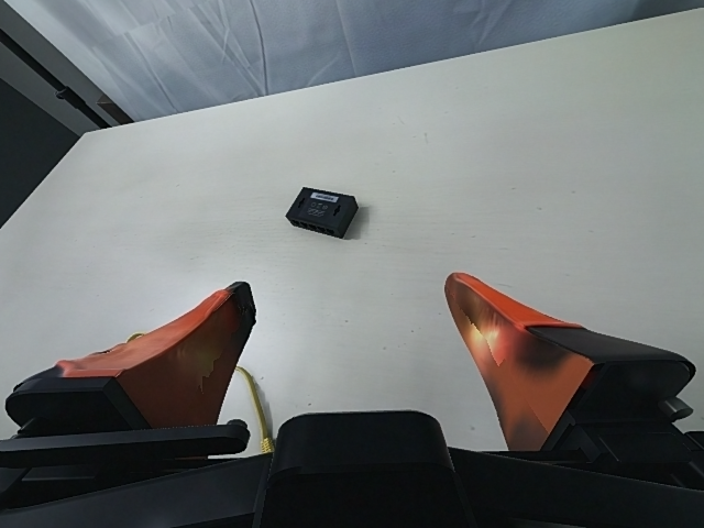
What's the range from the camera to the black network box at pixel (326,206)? 32.7 cm.
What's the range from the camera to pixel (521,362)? 7.7 cm.
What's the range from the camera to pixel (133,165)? 56.8 cm.
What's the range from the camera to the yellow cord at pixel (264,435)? 23.9 cm.
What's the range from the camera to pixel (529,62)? 38.2 cm.
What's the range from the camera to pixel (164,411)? 6.7 cm.
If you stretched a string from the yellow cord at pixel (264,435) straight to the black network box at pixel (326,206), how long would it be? 25.8 cm.
